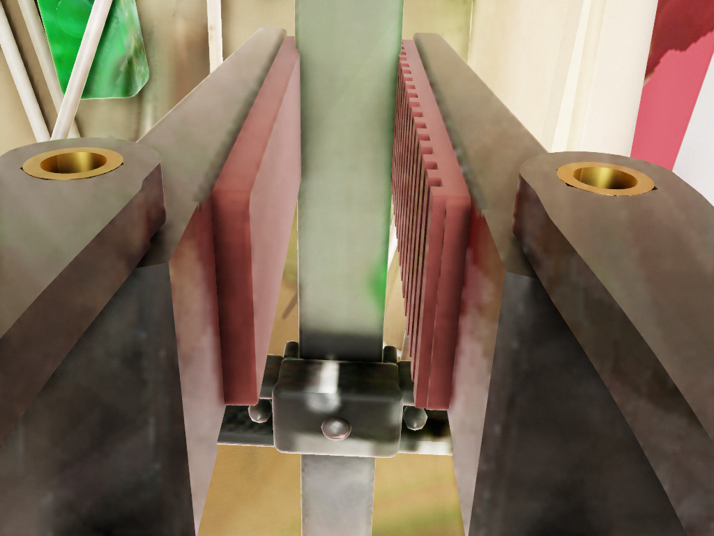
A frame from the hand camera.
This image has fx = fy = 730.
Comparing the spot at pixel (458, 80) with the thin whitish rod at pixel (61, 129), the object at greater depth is the thin whitish rod at pixel (61, 129).
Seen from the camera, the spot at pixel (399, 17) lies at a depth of 106 mm.
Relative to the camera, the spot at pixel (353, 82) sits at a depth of 111 mm.
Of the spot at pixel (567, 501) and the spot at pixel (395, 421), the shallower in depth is the spot at pixel (567, 501).
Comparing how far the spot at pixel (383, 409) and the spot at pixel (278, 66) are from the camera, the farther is the spot at pixel (383, 409).
